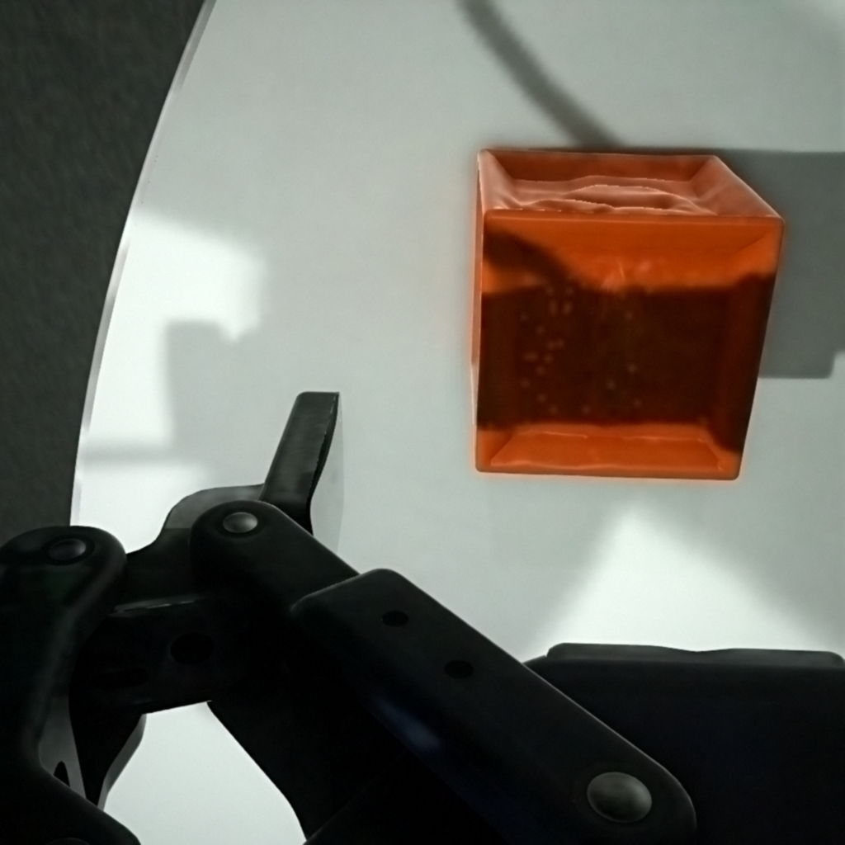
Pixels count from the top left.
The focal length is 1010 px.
In the gripper's camera frame: up or down to point at the spot at (x=540, y=507)?
a. up b. down
=> b
Which way must you shift to be aligned with the spot at (x=330, y=201): left or right?
a. left b. right
=> a
What tool-frame translation puts the tip on the orange block at (x=568, y=271)? Round it.
=> Left: 0 in, then up: 1 in, then forward: 1 in
how much further forward from the fingertips to the spot at (x=540, y=507)
a. 6 in b. 3 in
=> b
Relative to my fingertips, how far to the side is the spot at (x=701, y=357)?
a. left: 1 in b. right: 1 in
=> b
Determine, in the wrist camera frame, whether the TCP must shift up or down to point straight at the spot at (x=330, y=201).
a. up b. down
=> a
